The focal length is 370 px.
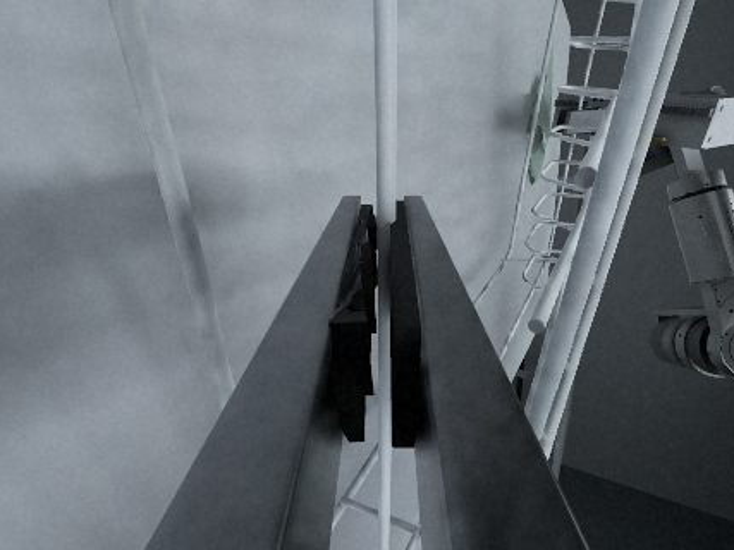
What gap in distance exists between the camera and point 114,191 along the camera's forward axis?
11.1 cm

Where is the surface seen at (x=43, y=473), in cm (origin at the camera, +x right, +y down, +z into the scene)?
(-8.7, 5.4, 10.5)

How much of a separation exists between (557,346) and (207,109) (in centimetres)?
13.1

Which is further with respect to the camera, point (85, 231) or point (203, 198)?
point (203, 198)

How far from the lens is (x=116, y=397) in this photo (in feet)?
0.387

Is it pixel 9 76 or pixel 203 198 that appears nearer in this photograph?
pixel 9 76

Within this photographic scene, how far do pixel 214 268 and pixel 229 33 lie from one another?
0.084m

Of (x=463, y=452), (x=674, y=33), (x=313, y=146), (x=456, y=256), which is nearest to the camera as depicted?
(x=463, y=452)

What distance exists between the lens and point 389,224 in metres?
0.067

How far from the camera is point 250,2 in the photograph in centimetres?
14.1

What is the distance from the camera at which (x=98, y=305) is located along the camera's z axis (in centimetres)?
11.1

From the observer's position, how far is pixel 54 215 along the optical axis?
10.0 centimetres

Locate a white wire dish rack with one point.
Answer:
[587, 238]

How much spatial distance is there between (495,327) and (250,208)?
1.512 feet

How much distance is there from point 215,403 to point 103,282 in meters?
0.062

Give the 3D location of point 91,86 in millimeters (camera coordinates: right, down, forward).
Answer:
(-74, -50, 104)

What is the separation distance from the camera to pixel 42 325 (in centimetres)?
10.1

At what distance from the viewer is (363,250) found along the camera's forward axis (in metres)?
0.057
